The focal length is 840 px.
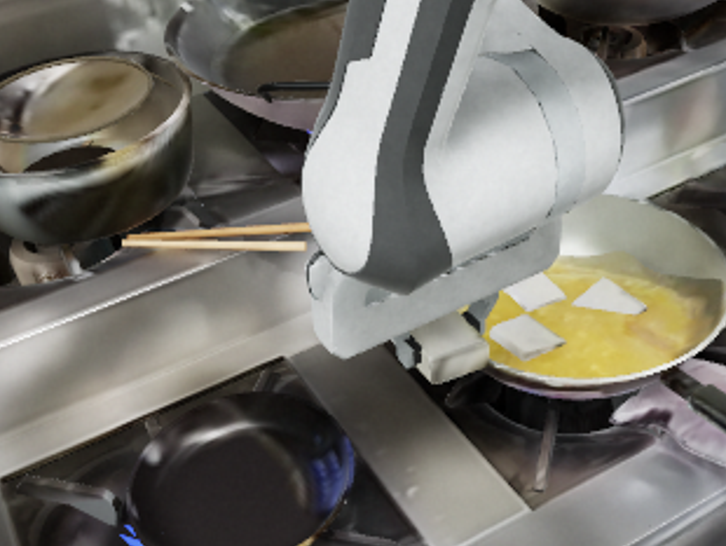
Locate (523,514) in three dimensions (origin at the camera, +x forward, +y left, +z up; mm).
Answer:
(691, -139, -209)

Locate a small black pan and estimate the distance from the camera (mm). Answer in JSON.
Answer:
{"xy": [190, 495], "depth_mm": 718}

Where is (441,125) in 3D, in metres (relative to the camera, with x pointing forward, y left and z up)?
(0.377, -0.034, 0.060)

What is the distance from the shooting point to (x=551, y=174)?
0.438 m

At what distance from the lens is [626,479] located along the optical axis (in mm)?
710

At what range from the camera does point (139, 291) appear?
82.8 cm

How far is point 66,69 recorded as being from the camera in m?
0.983

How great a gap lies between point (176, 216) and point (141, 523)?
0.348 m

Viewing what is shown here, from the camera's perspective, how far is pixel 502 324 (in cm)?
81.4

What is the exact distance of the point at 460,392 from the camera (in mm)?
797

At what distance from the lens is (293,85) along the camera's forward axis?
31.55 inches

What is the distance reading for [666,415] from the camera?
0.737 metres

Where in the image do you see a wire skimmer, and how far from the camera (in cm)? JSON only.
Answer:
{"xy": [85, 83], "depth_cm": 97.4}
